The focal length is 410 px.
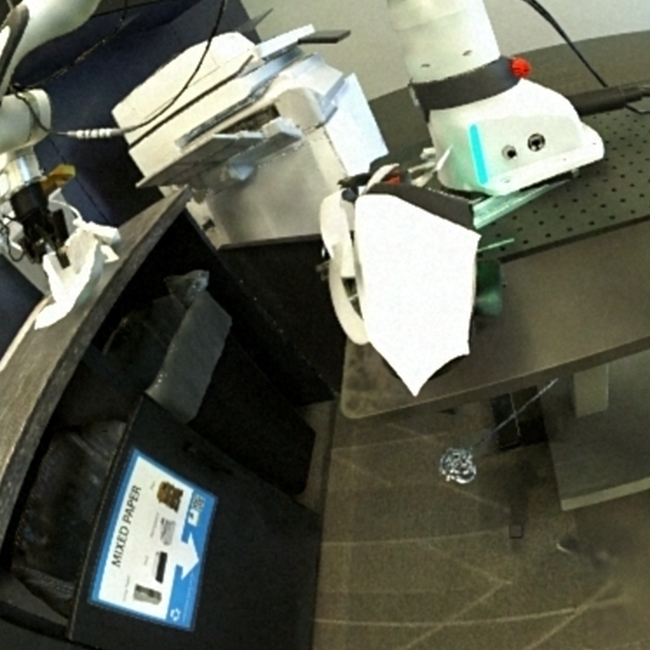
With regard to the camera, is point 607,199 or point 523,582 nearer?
point 607,199

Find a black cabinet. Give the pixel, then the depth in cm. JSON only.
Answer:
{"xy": [176, 523], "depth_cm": 68.6}

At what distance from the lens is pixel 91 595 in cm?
48.2

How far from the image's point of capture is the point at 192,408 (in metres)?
0.869

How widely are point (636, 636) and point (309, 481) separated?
101.7cm

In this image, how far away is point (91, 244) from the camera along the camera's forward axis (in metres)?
0.741

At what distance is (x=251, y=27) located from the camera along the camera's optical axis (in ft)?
3.542

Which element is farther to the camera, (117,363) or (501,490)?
(117,363)

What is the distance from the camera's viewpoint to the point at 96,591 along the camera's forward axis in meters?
0.492

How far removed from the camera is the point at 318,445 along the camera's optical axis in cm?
132.8

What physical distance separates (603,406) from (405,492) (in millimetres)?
575

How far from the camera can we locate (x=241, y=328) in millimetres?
1223

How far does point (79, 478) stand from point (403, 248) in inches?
41.12

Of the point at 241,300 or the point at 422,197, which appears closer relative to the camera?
the point at 422,197

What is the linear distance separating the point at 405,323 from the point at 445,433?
0.980m

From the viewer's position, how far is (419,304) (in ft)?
0.744

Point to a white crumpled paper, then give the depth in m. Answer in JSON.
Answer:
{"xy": [81, 283], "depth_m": 0.642}

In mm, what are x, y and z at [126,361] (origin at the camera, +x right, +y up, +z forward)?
(-599, -109, 1132)

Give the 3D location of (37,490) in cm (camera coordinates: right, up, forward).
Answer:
(-71.9, -38.9, 77.9)
